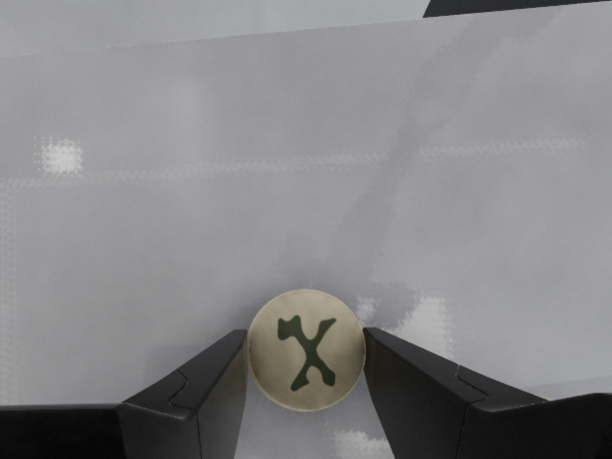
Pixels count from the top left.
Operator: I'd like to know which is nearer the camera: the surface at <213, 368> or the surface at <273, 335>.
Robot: surface at <213, 368>
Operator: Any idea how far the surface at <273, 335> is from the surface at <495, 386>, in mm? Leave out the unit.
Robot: 56
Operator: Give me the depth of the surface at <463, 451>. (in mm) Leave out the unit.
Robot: 56
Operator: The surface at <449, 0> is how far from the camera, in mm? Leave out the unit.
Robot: 364
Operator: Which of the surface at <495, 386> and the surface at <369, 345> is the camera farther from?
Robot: surface at <369, 345>
